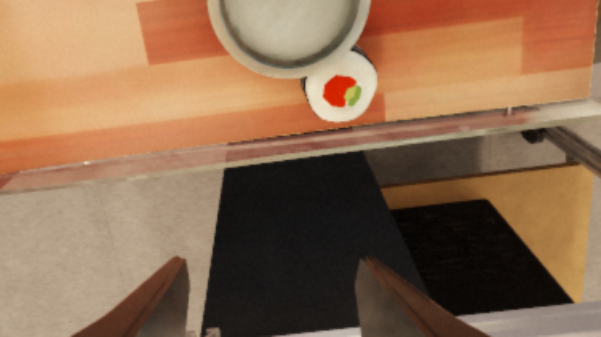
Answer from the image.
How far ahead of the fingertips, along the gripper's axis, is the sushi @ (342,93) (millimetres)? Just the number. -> 125
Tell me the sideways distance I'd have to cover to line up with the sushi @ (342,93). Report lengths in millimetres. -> right by 34
